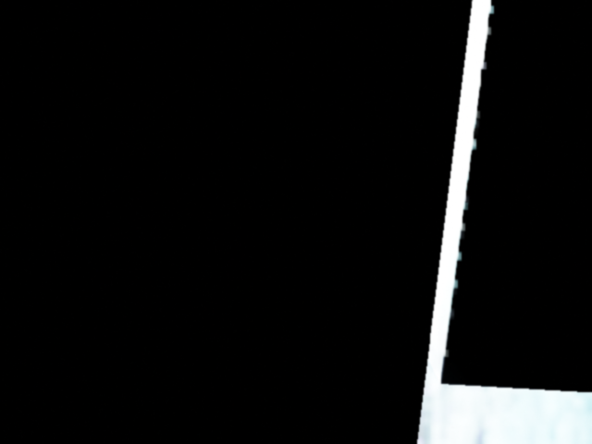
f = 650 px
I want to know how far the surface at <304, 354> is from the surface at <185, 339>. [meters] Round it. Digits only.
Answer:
0.13
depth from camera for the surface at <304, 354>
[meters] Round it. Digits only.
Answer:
0.69
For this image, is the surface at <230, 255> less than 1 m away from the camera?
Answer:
yes
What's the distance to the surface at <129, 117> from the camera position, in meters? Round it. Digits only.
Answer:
0.63
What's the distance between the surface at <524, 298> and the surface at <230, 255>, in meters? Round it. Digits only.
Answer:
0.31
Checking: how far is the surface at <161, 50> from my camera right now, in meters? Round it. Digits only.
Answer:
0.62
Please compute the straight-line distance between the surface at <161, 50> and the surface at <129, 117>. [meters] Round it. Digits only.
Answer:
0.07
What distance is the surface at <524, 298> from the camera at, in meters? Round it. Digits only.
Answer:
0.68
